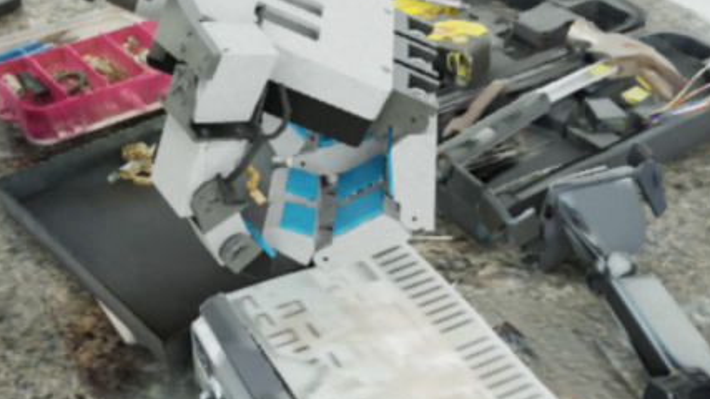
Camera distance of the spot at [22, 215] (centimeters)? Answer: Depth: 68.7 cm.
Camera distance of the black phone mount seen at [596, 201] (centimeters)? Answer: Depth: 60.6 cm.
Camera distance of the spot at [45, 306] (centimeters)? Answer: Depth: 63.5 cm.
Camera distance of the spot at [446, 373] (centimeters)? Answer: Depth: 51.9 cm.
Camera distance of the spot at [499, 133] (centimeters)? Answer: Depth: 72.5 cm.
